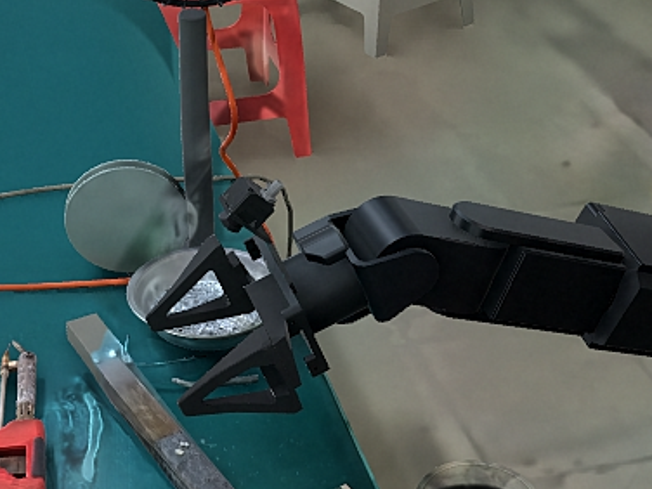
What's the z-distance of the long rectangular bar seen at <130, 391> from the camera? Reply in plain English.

99.1 cm or so.

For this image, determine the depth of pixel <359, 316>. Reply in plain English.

Roughly 90.6 cm from the viewpoint.

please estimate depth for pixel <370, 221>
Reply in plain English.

The camera is 89.2 cm from pixel <370, 221>.

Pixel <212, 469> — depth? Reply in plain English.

Roughly 92.1 cm from the viewpoint.

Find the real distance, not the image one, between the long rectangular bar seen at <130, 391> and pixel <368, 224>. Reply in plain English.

My estimate is 24.3 cm.

